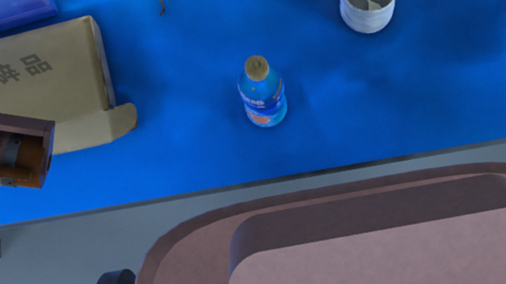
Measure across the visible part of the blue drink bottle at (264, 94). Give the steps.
Real span ≈ 5.6 cm
Opposite edges: (243, 100), (284, 90)
Apparent span = sqrt((284 - 243)^2 + (100 - 90)^2) = 42 px
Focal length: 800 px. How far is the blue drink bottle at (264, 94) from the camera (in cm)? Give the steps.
Depth = focal length * real span / apparent span = 800 * 5.6 / 42 = 106.7 cm
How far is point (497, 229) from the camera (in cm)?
38.1
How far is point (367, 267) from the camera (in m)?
0.378
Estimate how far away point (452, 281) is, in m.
0.385
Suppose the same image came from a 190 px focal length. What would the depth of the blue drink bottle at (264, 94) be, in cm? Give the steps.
Depth = focal length * real span / apparent span = 190 * 5.6 / 42 = 25.3 cm
